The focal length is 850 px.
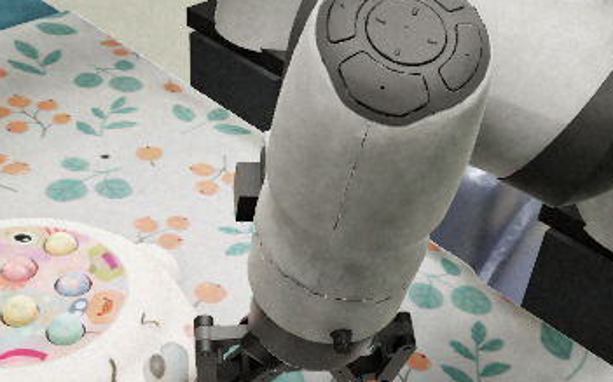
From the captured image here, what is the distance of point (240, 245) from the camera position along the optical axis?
75.5 cm

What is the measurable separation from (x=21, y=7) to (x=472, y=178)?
571 mm

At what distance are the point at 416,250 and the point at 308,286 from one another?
5.4cm

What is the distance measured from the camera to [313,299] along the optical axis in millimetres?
408

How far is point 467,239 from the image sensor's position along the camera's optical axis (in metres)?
0.92

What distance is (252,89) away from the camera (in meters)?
1.02

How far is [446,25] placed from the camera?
33.4 centimetres

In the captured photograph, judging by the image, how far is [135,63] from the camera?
98.7 cm

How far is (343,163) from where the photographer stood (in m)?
0.33

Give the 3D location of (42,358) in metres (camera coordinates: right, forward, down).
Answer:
(-0.172, 0.574, 0.111)

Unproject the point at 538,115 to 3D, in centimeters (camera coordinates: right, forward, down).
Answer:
(10.9, 39.4, -3.5)

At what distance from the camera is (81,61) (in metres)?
0.98

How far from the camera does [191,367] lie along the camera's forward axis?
61.5 centimetres

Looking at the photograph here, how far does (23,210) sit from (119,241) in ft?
0.46

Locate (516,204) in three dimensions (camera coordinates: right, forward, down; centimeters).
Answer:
(23.8, 95.2, 1.5)

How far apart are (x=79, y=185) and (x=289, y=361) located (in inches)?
15.50
